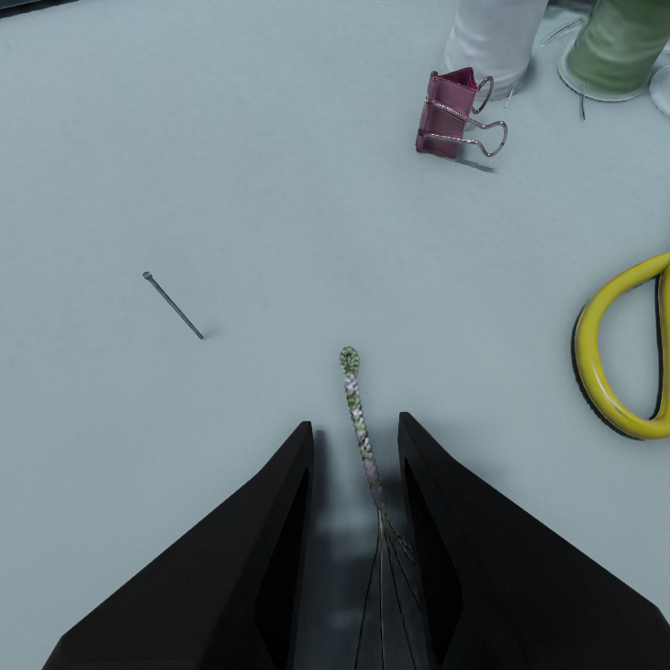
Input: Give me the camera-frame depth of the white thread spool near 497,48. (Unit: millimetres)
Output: 173 mm.
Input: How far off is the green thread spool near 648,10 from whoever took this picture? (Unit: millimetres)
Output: 155 mm.
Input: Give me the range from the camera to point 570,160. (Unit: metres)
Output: 0.171 m.
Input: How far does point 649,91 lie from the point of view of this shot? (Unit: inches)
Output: 7.3 in.
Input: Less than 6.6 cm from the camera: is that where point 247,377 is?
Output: No.
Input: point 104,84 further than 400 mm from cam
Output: No.
